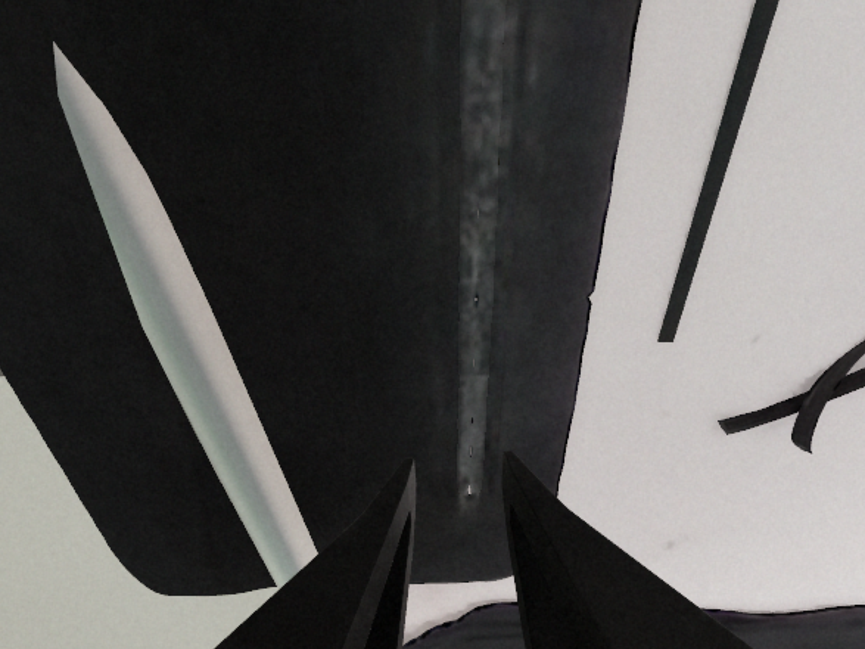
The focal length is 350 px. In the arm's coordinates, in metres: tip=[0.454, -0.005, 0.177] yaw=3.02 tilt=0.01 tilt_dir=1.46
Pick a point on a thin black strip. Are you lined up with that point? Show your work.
Thin black strip: at (737, 108)
Where the gripper would land: (454, 357)
Offset right in the image ≈ 0.114 m
Offset up in the image ≈ 0.108 m
Image right, in the arm's axes = (cos(yaw), sin(yaw)) = (cos(3.02), sin(3.02)) = (-0.993, 0.121)
Image up, in the arm's axes = (-sin(yaw), cos(yaw)) = (-0.121, -0.993)
Move = offset right · image right + offset up · image up = 0.114 · (-0.993, 0.121) + 0.108 · (-0.121, -0.993) = (-0.126, -0.093) m
New position = tip + move = (0.454, -0.005) + (-0.126, -0.093) = (0.328, -0.098) m
Length of the move = √((-0.126)² + (-0.093)²) = 0.157 m
Lined up (within 0.02 m)? 0.157 ≥ 0.02, so no
